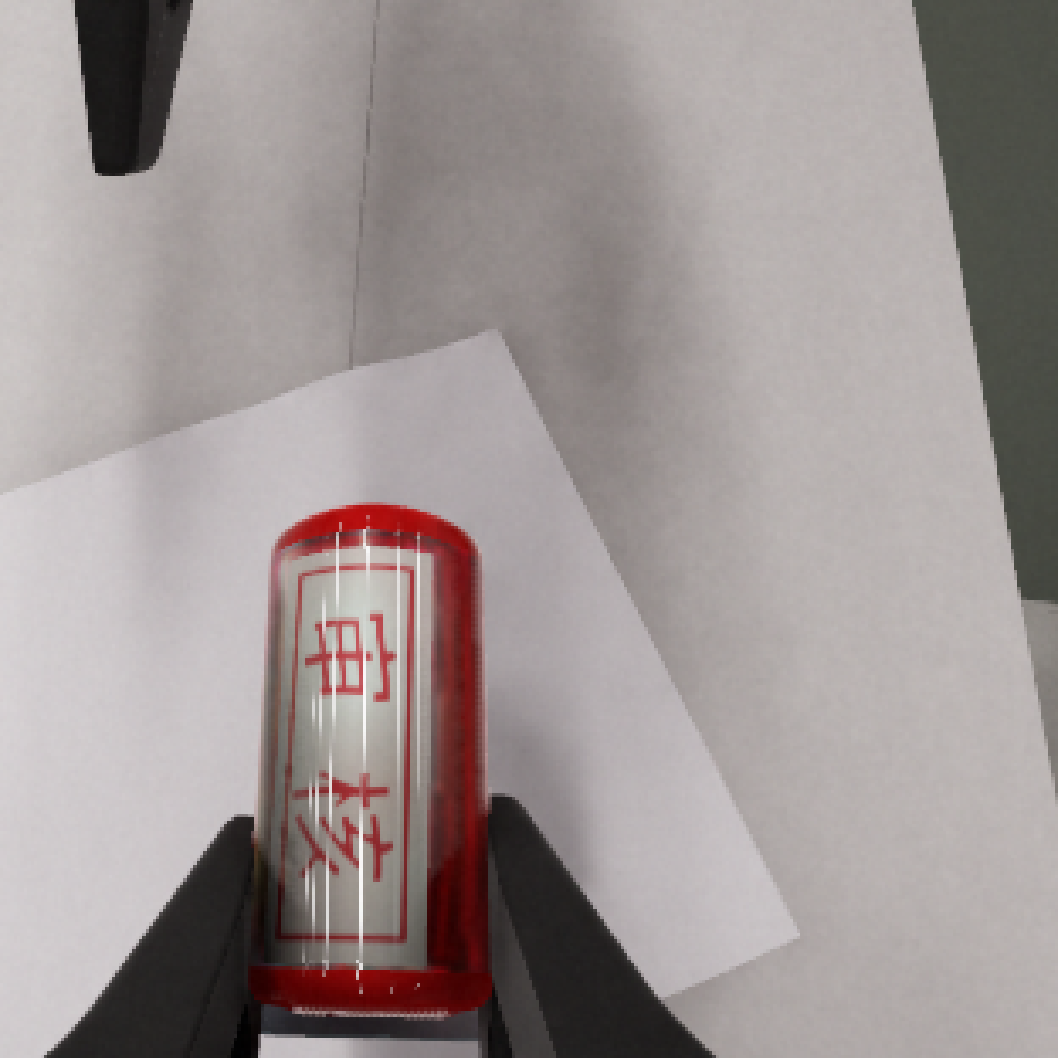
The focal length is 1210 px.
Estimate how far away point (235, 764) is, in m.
0.175
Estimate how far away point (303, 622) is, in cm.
10.1
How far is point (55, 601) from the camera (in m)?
0.184
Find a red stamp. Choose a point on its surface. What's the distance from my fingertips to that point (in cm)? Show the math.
Where the fingertips would meet: at (371, 857), depth ≈ 10.9 cm
Red stamp: at (354, 954), depth ≈ 8.7 cm
Ahead = object depth − fingertip depth = 8.7 − 10.9 = -2.2 cm
Right of the fingertips ≈ -0.2 cm
Down from the fingertips ≈ -0.2 cm
Straight-line distance = √(ahead² + right² + down²) = √((-2.2)² + (-0.2)² + (-0.2)²) = 2.2 cm
